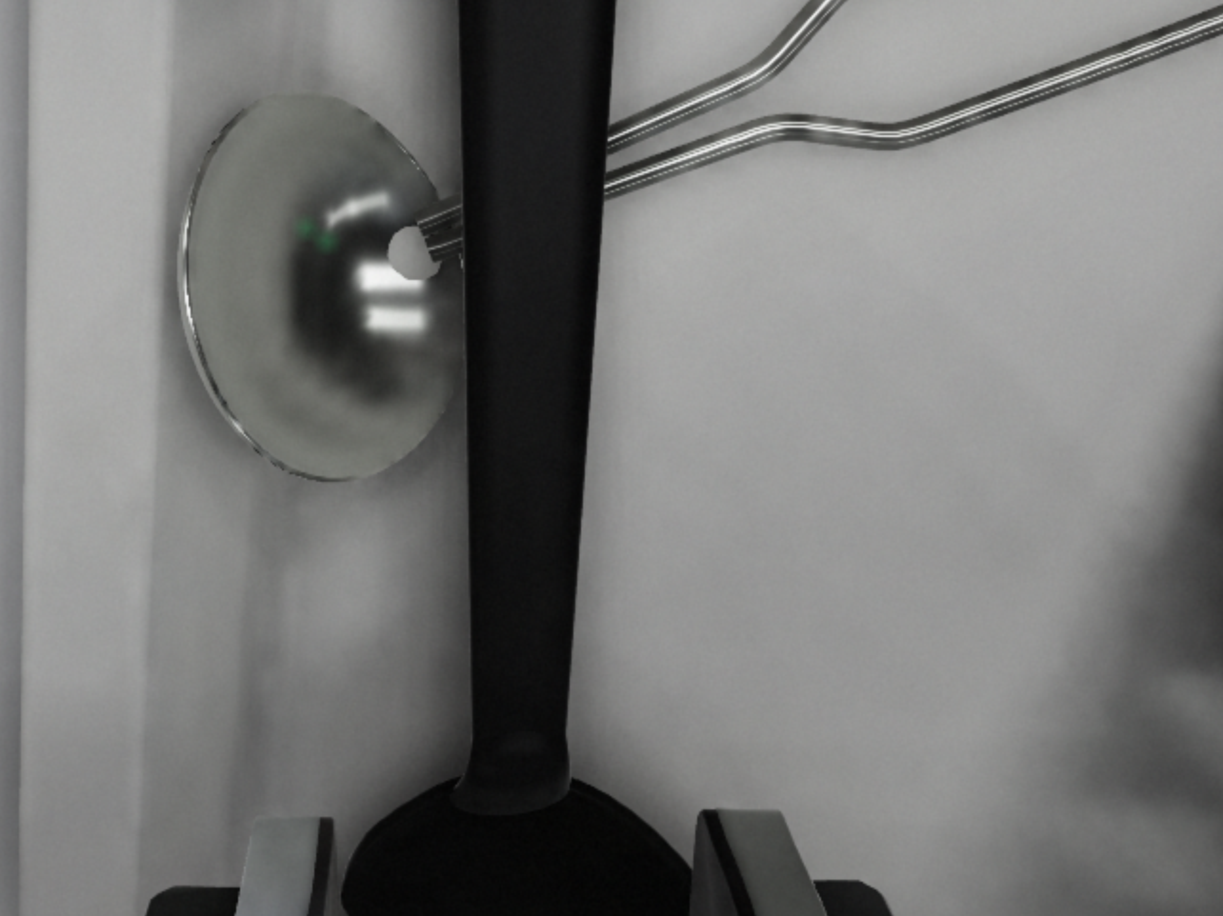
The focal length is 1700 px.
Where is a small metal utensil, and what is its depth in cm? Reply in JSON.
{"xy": [294, 273], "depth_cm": 17.4}
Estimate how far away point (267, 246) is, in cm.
17.1
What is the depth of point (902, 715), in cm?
19.4
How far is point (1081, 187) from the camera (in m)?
0.172
